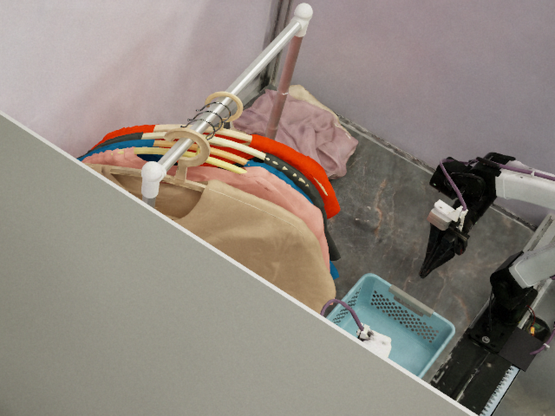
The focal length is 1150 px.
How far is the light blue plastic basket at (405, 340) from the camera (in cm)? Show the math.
Physical size ≈ 21.7 cm
Opposite edges: (348, 291), (440, 354)
Size in pixels = √((440 − 348)² + (354 − 291)²) = 112 px
Distance = focal length × physical size ÷ size in pixels = 1150 × 21.7 ÷ 112 = 222.8 cm
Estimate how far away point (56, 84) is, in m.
2.002
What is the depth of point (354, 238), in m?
2.506
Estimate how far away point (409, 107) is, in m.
2.689
